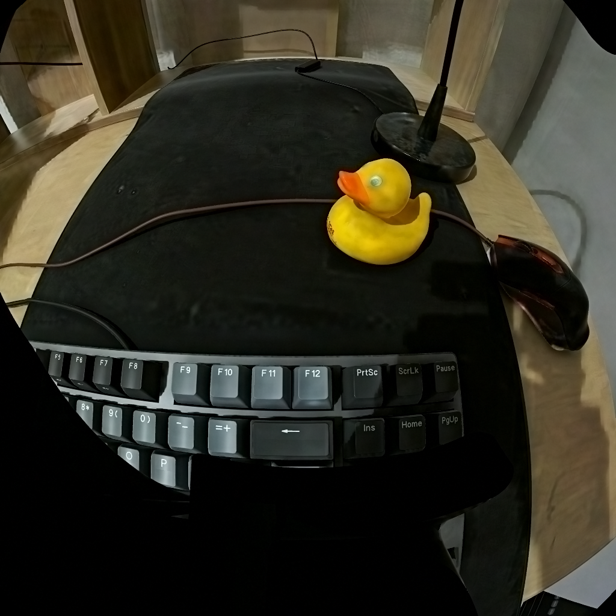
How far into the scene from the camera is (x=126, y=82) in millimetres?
333

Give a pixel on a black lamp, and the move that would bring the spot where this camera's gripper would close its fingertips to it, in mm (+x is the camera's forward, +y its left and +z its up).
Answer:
(422, 159), offset (154, -118, 205)

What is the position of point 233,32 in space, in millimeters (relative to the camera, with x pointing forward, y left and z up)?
(372, 150, 552)

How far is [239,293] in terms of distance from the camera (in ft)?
0.597

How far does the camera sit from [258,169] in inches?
9.60

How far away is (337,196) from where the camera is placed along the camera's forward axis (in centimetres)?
22.8

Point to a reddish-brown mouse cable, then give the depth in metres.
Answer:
(112,242), 0.196 metres

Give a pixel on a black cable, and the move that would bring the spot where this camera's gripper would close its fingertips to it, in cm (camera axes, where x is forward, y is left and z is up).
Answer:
(110, 326), offset (8.5, 12.2, 5.2)

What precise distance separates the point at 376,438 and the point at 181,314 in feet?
0.451

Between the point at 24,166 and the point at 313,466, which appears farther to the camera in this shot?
the point at 24,166

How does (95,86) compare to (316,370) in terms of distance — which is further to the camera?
(95,86)

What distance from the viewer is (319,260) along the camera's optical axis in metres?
0.195

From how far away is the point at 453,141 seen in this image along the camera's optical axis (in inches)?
10.06

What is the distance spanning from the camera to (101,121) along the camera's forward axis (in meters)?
0.323

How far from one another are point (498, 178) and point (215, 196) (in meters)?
0.318

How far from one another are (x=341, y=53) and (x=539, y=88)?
0.534 metres

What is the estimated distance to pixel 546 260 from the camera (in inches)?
6.55

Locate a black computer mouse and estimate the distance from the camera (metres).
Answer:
[556,313], 0.156 metres

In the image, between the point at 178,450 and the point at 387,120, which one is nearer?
the point at 178,450

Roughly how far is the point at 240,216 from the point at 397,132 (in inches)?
7.44

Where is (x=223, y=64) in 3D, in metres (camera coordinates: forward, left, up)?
(0.400, 0.164, 0.474)

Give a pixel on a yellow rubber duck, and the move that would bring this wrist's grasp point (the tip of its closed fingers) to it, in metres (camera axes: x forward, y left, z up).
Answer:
(397, 219), offset (0.107, -0.072, 0.125)
